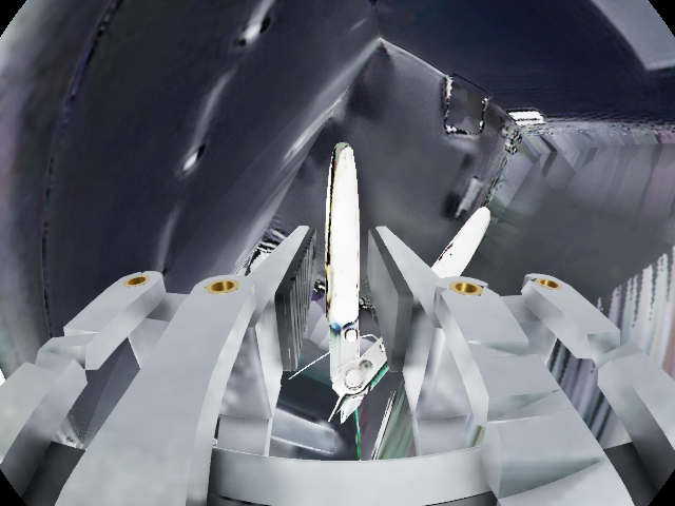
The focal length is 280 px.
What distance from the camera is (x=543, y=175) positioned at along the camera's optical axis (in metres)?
0.10

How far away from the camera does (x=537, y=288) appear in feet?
0.13

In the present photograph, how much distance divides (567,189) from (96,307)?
0.14m

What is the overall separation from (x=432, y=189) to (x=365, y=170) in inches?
1.30

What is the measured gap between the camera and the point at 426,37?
0.268ft

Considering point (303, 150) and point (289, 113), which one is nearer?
point (289, 113)

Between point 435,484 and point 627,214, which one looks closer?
point 435,484

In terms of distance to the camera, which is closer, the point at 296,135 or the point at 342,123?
the point at 296,135

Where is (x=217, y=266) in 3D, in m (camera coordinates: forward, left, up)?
(0.098, 0.045, -0.005)

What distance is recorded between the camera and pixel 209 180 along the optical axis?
0.06 m

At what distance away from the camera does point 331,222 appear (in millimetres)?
110

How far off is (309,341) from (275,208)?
3.10 inches

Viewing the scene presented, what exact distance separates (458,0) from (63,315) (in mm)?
127

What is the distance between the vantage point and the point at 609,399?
18 mm

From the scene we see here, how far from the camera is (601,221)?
57 mm

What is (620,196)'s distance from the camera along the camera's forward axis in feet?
0.17

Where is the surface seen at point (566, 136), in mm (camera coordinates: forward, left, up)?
(79, -95, 48)

